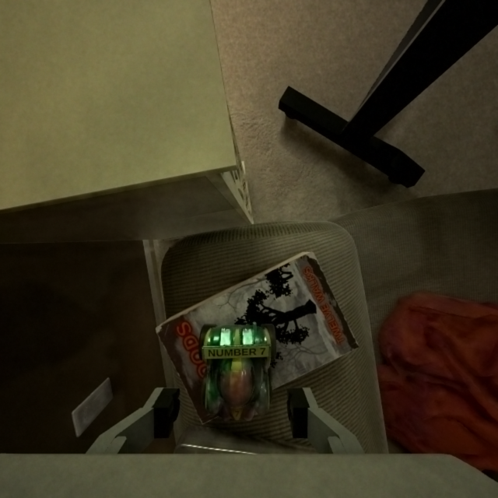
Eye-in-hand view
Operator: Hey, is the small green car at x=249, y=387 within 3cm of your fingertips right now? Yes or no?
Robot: Yes
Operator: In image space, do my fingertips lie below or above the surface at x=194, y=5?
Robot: Below
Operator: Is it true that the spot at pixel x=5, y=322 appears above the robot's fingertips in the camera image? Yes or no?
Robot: Yes
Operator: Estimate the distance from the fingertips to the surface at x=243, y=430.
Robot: ~13.7cm
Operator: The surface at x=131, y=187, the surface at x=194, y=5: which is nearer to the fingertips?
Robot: The surface at x=131, y=187
